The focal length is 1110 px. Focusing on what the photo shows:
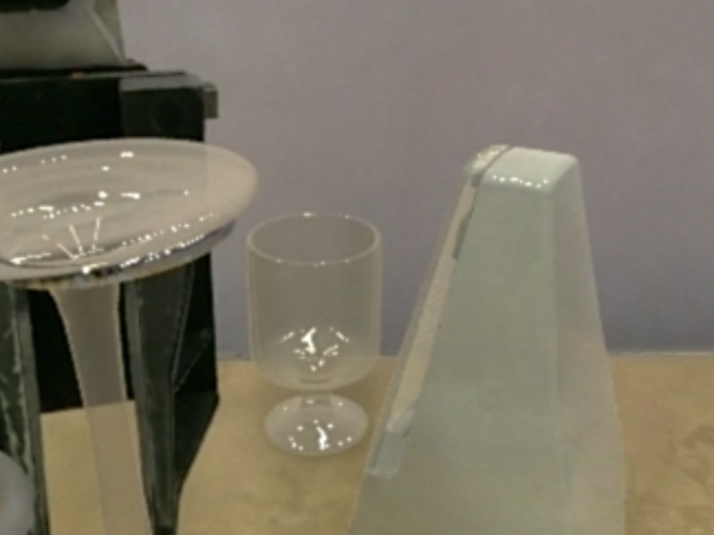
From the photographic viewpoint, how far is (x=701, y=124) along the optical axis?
0.690 meters

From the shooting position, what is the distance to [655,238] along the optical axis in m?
0.723

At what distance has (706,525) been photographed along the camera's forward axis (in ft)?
1.763

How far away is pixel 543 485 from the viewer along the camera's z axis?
16.90 inches

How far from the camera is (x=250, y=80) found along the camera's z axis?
682mm

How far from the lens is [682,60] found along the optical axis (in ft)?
2.207

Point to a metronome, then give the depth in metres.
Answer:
[466,525], 0.449 metres

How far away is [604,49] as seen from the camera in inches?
26.40
